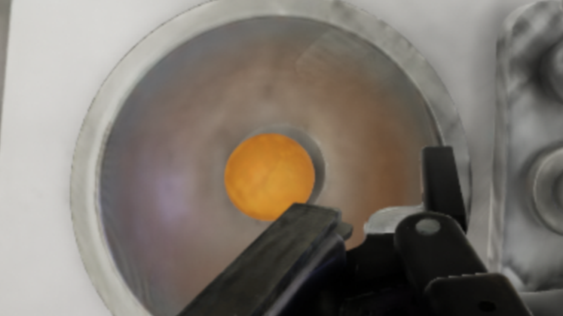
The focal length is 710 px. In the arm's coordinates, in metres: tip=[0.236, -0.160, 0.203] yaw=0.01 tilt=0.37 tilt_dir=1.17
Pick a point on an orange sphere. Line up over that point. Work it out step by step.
Orange sphere: pixel (281, 165)
Going straight down, the gripper lands at: (389, 143)
Error right in the picture: about -0.052 m
Error up in the picture: about -0.007 m
Picture right, in the arm's axes = (cos(yaw), sin(yaw)) = (cos(0.01), sin(0.01)) = (1.000, 0.010)
Picture up, in the arm's axes = (-sin(yaw), cos(yaw)) = (-0.010, 1.000)
Move = error right * picture right + error up * picture up = -0.052 * (1.000, 0.010) + (-0.007) * (-0.010, 1.000) = (-0.052, -0.008) m
Goal = tip + move = (0.236, -0.160) + (-0.052, -0.008) = (0.184, -0.168) m
Distance to move = sqrt((-0.052)^2 + (-0.008)^2) = 0.053 m
Already lined up (within 0.02 m)? 0.053 >= 0.02, so no
